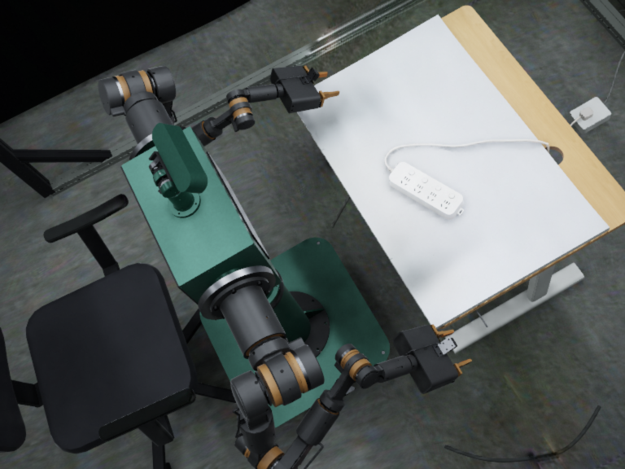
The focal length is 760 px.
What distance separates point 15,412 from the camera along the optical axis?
2.086 meters

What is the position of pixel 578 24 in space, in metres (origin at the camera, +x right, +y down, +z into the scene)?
(1.028, -0.814, 2.932)

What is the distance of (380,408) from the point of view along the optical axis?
2526mm

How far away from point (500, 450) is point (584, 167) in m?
0.966

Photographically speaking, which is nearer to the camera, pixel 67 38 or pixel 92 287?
pixel 92 287

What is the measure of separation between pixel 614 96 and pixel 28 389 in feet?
7.388

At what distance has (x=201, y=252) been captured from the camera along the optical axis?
1490 mm

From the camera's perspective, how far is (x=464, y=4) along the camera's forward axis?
10.066 feet

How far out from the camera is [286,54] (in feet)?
10.319

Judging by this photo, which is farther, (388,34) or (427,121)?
(388,34)

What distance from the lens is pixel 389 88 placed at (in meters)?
2.162

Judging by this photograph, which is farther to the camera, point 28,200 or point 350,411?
point 28,200

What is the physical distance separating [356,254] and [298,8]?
45.59 inches

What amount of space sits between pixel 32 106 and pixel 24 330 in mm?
992

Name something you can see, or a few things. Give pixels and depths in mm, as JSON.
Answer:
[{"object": "office chair", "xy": [109, 389], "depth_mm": 2197}, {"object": "white power strip", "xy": [419, 192], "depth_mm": 1988}]

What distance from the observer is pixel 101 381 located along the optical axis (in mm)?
2211

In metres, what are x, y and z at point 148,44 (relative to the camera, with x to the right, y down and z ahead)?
(-0.698, -0.808, 3.224)

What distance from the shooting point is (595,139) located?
273.8 centimetres
